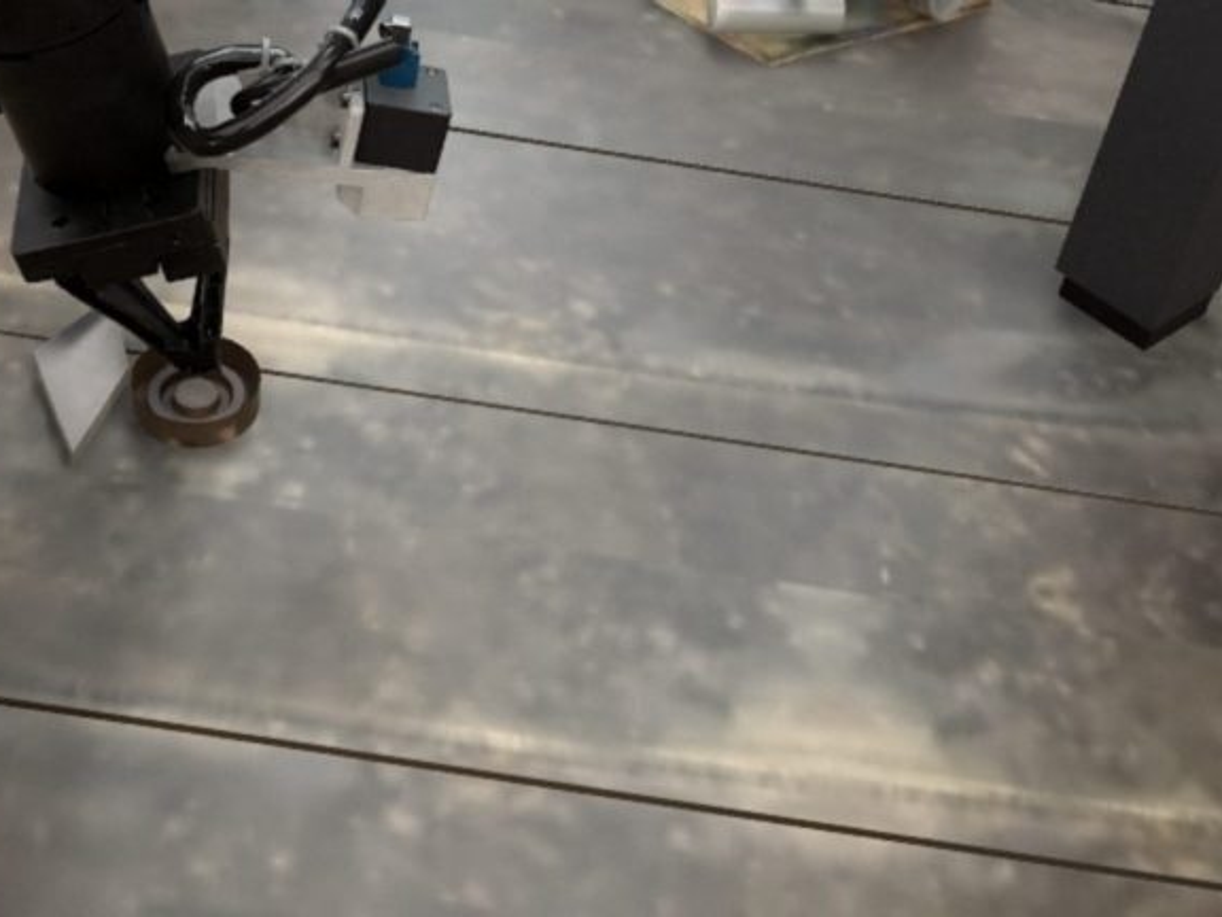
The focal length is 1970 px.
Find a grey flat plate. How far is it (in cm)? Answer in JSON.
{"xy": [79, 368], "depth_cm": 74.8}
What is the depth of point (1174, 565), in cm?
73.5
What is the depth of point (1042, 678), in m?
0.69
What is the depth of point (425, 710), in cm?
65.1
